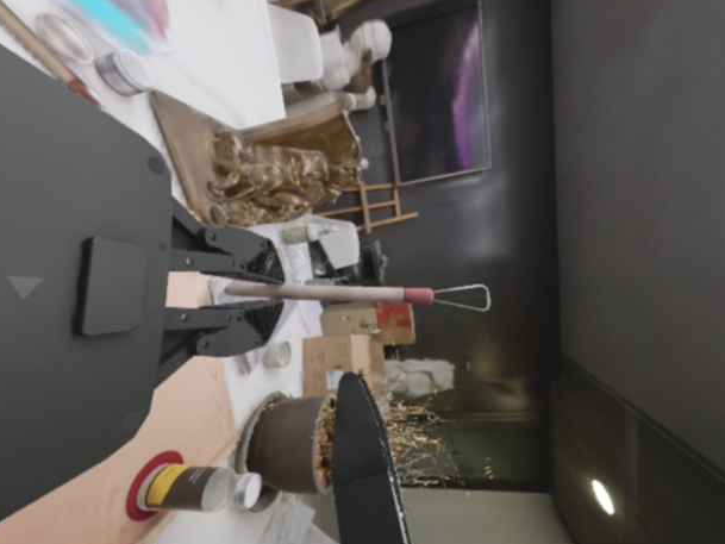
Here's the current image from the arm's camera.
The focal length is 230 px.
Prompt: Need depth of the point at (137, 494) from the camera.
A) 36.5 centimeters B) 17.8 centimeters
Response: A)

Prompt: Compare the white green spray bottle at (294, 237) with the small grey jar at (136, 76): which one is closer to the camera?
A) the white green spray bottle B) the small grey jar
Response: B)

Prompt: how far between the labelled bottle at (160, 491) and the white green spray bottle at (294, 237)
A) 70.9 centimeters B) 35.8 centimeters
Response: A)

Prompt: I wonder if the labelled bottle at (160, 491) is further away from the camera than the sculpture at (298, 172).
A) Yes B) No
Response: B)

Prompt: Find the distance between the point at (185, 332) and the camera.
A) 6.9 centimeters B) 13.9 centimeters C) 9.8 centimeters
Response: C)

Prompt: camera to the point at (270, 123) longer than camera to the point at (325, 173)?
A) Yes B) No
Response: B)

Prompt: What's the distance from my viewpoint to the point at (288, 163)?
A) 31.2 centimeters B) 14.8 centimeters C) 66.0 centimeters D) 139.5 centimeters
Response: C)

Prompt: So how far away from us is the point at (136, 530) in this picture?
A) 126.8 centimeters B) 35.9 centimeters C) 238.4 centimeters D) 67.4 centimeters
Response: B)

